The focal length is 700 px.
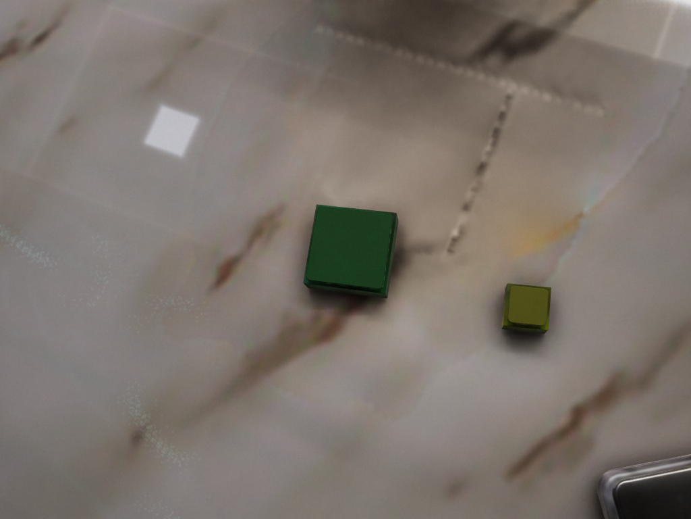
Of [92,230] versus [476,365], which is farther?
[92,230]

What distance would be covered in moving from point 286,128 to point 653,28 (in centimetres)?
15.4

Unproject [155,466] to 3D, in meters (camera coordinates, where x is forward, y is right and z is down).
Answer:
(0.270, -0.073, 0.079)

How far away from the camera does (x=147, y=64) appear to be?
31.1cm

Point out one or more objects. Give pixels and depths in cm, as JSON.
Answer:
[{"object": "olive green toy brick", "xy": [518, 301], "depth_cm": 25.2}]

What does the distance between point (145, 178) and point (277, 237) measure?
6.4 cm

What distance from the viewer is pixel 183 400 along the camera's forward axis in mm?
274

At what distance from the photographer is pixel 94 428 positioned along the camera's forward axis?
27.7 centimetres

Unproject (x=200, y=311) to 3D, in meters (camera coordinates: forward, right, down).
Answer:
(0.281, -0.058, 0.021)

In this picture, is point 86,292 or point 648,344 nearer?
point 648,344

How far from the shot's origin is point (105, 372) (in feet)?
0.922

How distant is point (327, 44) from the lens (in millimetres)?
300

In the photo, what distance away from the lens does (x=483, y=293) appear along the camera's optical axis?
26.7 centimetres

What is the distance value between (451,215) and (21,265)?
0.181 metres

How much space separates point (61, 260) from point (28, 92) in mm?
82

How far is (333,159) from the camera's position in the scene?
0.945 ft

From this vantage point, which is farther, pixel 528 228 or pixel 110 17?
pixel 110 17

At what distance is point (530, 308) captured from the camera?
0.251 metres
